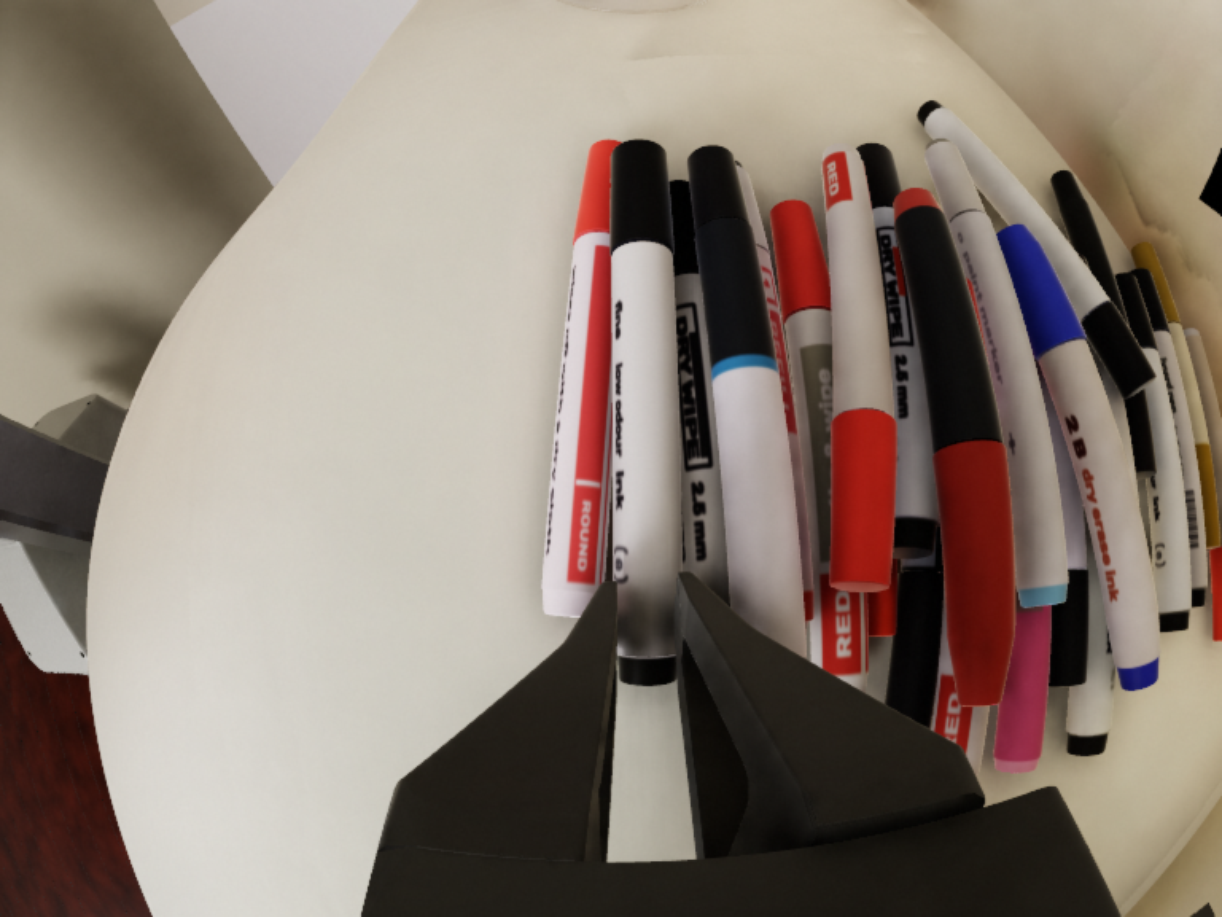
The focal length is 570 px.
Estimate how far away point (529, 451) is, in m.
0.14
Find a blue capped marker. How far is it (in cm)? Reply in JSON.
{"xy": [1087, 456], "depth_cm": 11.8}
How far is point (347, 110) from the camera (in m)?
0.18
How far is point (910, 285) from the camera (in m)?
0.13
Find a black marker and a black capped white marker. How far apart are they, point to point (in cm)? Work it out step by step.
Black marker: pixel (928, 287), depth ≈ 12.2 cm
Black capped white marker: pixel (648, 460), depth ≈ 12.3 cm
Offset across the image ≈ 8.3 cm
Depth offset = 12.3 − 12.2 = 0.1 cm
Straight-line distance = √(offset across the image² + depth offset²) = √(8.3² + 0.1²) = 8.3 cm
